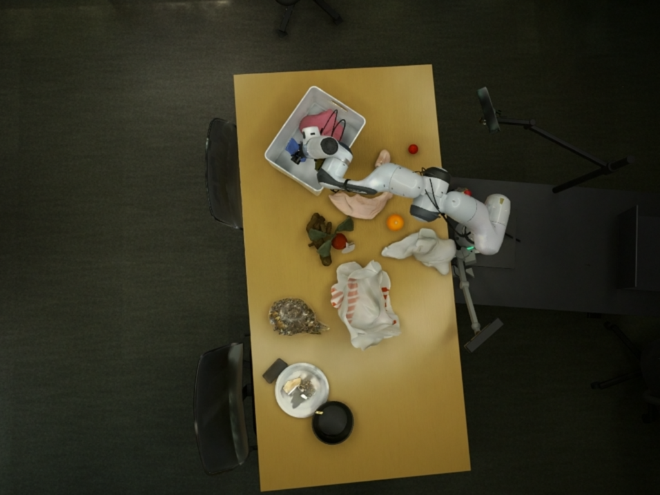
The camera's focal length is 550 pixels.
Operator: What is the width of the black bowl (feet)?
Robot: 0.6 feet
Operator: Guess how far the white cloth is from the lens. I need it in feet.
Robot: 7.8 feet
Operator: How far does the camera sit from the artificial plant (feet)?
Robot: 7.8 feet
